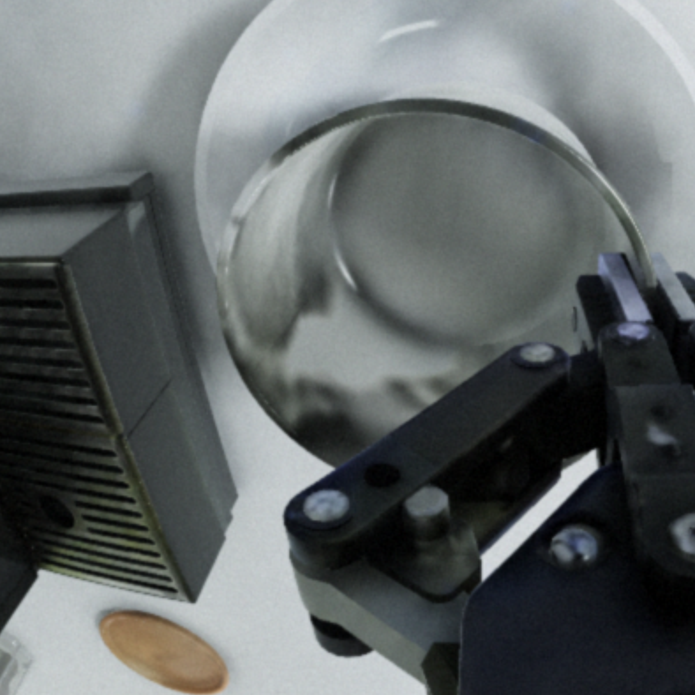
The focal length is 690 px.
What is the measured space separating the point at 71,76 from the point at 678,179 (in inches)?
9.12

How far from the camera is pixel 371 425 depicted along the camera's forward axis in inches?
7.70

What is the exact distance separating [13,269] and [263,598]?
10.39 inches

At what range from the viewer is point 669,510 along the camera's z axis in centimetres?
7.0

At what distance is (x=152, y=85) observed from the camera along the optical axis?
24.5 centimetres

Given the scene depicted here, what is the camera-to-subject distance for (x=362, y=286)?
8.97 inches

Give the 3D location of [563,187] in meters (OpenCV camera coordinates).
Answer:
(0.064, -0.047, 0.194)

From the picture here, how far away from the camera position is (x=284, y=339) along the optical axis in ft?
0.63

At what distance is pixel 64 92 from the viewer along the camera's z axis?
0.837 feet

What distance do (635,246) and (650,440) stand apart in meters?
0.06

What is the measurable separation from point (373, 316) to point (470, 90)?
0.295ft

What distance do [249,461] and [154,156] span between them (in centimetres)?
15.3

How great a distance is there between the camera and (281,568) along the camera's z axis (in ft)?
1.24

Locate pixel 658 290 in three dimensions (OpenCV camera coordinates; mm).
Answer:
(65, -11, 133)

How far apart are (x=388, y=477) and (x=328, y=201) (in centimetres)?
13.7

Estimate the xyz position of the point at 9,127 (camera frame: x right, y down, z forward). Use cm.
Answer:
(-15.3, -9.0, 27.1)

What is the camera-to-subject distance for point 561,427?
11.6 centimetres

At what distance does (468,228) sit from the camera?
0.21 m
